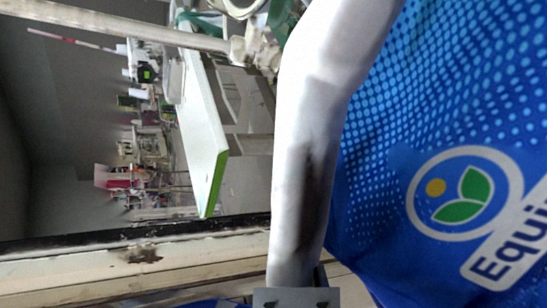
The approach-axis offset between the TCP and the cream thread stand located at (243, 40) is 5.4 in.
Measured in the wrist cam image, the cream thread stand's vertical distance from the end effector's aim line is 6.9 in up.
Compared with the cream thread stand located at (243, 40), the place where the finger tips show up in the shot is lower.
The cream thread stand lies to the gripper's left.
